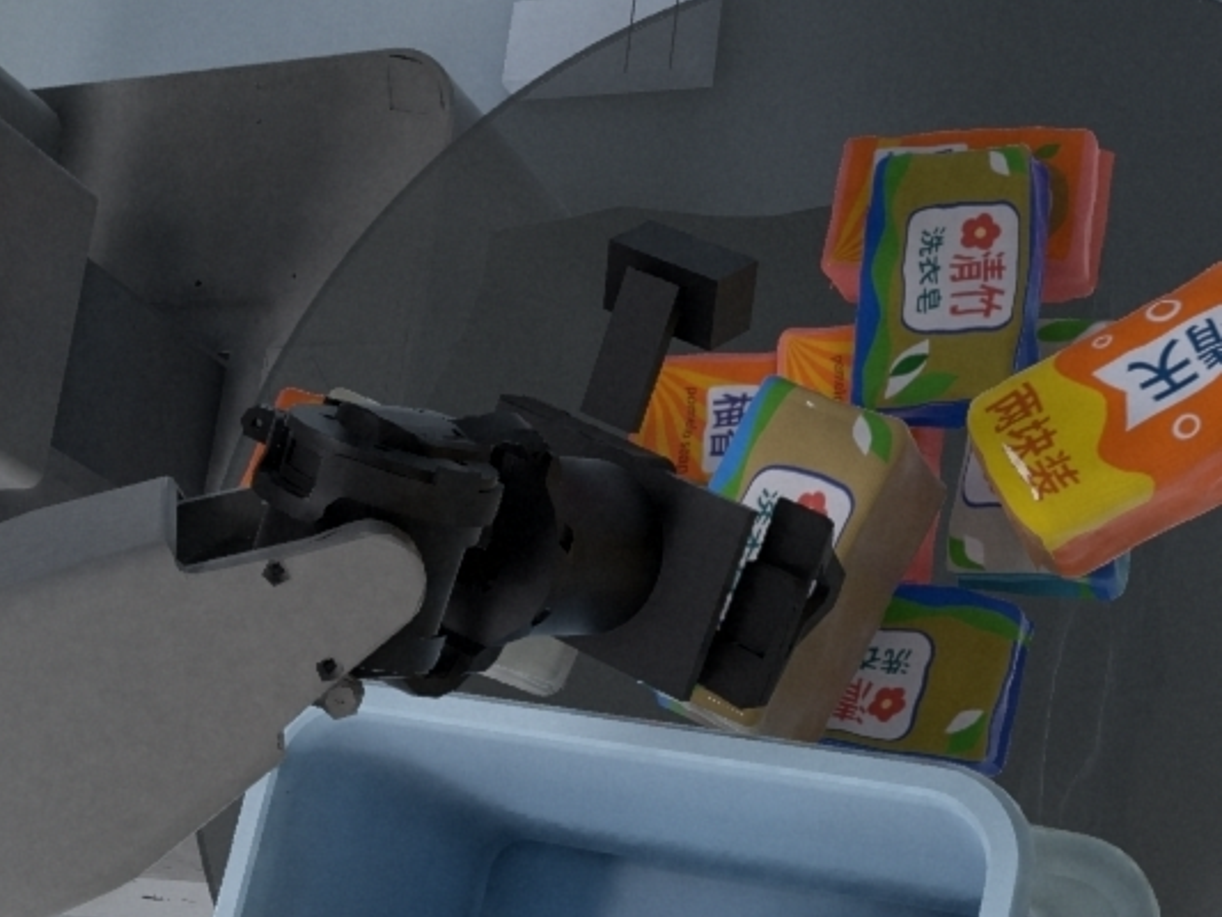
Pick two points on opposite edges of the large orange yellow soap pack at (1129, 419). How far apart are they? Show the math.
Physical span ≈ 8.0 cm
Edges: (1085, 337), (1185, 520)
Span in the image = √((1185 - 1085)² + (520 - 337)²) = 209 px
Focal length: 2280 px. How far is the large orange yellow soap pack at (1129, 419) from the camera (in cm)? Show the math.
Distance from the camera = focal length · physical span / span in the image = 2280 · 8.0 / 209 = 87.3 cm
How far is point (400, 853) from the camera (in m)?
0.912
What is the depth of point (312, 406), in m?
0.644
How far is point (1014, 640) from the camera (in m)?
0.880
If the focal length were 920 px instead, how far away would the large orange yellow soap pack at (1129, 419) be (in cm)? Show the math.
Distance from the camera = focal length · physical span / span in the image = 920 · 8.0 / 209 = 35.2 cm
